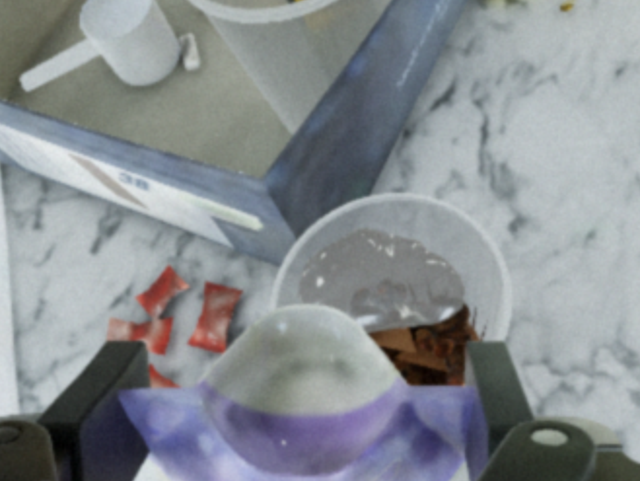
[request] If you measured from the camera, would pixel <563, 213> or pixel <82, 226> be closer?
[reply] pixel <563, 213>
[request] What's the difference between how far the wrapped sweet @ <158, 296> is and how far pixel <218, 437> is from the camera?
[reply] roughly 36.7 cm
[request] What depth does the camera see pixel <160, 74> at?
[reply] roughly 58.0 cm
